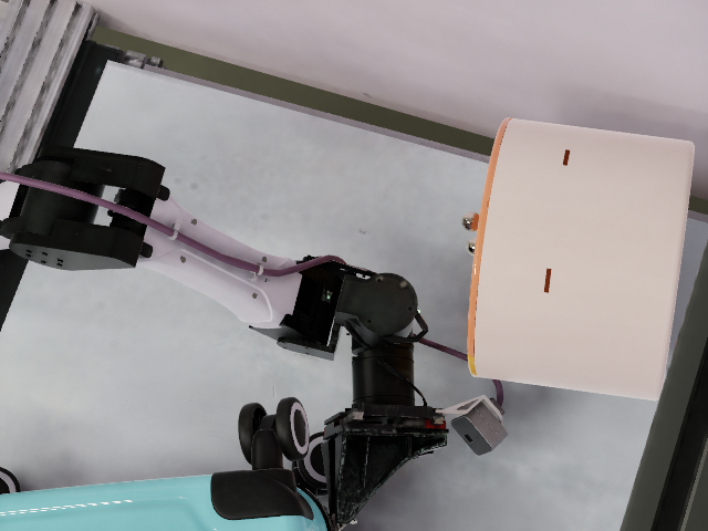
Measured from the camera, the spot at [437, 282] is 162 centimeters away.
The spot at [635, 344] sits 135 centimeters from the camera.
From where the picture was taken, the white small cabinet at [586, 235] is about 134 centimeters away.
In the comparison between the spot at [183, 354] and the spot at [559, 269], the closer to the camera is the spot at [559, 269].
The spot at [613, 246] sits 133 centimeters from the camera.
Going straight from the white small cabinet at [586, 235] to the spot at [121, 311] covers 54 centimeters.
